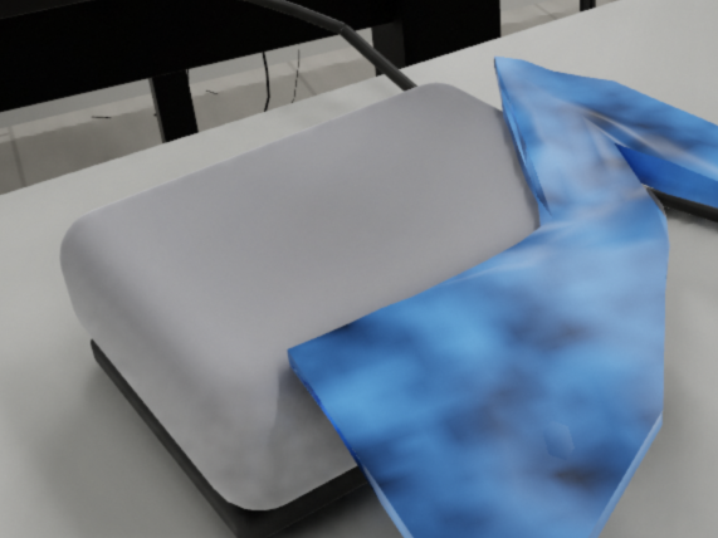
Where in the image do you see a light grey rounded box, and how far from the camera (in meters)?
[330,282], 0.183 meters

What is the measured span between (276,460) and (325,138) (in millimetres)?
76

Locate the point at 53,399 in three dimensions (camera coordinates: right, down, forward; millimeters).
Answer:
(-58, 25, 220)

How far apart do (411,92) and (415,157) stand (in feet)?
0.09

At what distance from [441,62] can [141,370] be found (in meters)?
0.17

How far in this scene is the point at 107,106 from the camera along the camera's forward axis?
2.01 meters

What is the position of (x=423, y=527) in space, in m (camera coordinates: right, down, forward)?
(0.008, 0.030, 0.136)

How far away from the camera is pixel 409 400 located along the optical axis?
0.15 m

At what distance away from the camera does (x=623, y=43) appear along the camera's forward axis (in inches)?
12.86

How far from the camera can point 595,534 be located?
0.13 metres

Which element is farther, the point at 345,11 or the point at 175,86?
the point at 175,86

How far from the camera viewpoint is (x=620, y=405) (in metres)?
0.15

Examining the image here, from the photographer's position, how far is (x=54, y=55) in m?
0.50

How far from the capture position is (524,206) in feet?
0.64

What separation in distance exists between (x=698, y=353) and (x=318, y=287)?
0.251ft

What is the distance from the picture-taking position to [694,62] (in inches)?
12.30

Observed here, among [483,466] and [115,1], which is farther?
[115,1]

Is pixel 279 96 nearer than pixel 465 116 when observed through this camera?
No
